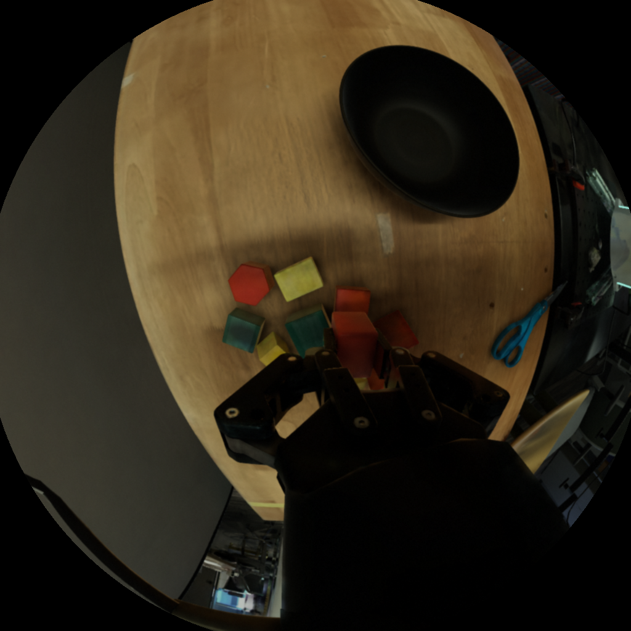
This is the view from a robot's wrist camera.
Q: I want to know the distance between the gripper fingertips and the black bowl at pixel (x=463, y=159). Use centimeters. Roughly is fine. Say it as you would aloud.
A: Twenty-three centimetres
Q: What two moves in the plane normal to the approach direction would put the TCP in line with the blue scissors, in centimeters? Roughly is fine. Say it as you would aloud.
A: Thirty centimetres to the right; zero centimetres up
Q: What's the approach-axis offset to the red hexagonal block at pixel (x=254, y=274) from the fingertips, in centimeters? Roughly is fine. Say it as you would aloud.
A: Four centimetres
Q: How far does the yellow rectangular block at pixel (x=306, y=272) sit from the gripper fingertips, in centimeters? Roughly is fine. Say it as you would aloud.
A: Seven centimetres
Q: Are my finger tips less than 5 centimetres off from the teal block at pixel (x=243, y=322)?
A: No
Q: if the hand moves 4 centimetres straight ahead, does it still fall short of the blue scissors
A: Yes
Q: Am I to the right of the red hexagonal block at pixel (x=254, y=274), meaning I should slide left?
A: Yes
